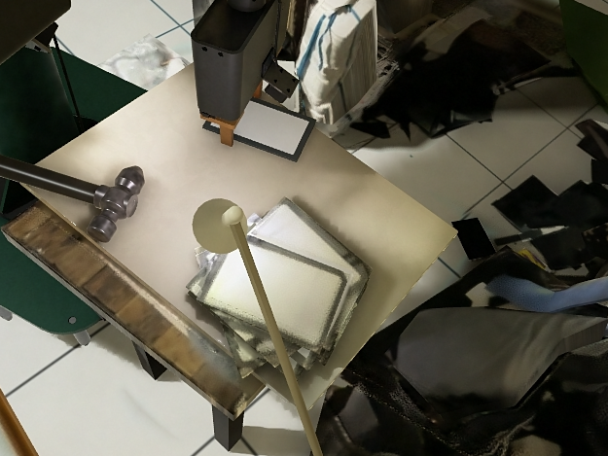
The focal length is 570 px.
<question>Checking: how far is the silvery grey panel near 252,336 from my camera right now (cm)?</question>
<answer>The silvery grey panel near 252,336 sits about 49.5 centimeters away.</answer>
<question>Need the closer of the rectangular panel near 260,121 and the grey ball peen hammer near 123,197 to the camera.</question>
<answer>the grey ball peen hammer</answer>
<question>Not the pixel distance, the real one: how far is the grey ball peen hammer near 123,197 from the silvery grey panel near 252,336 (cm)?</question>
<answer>Around 18.7 centimeters.</answer>
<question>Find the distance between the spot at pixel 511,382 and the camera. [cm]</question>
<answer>Looks like 93.8 centimeters.</answer>
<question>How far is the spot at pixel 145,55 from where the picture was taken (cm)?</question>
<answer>About 142.0 centimeters.</answer>
